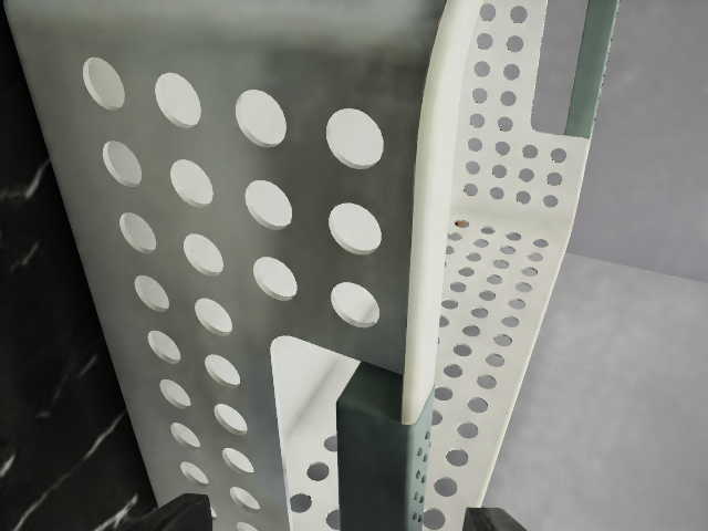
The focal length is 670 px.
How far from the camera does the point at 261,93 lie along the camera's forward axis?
7.73 inches

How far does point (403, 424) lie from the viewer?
104mm

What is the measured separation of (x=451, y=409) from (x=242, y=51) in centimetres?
21.9

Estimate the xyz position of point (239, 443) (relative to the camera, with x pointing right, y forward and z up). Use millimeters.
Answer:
(-26, 150, -40)

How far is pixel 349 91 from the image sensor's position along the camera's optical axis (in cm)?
8.9

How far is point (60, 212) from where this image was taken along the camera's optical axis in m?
0.138

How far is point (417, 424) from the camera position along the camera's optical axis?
0.105 metres

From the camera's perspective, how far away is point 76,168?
0.126 metres

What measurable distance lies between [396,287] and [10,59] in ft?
0.263

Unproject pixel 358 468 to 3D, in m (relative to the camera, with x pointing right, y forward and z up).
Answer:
(0.001, 0.115, -0.035)

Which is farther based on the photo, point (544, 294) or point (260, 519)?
point (544, 294)

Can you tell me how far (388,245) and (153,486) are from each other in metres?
0.125

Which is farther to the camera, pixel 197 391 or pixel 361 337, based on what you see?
pixel 197 391

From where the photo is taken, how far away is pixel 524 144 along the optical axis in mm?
375

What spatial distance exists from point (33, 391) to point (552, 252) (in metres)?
0.299

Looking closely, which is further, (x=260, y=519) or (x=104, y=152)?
(x=260, y=519)

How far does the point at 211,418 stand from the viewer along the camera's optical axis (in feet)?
0.494
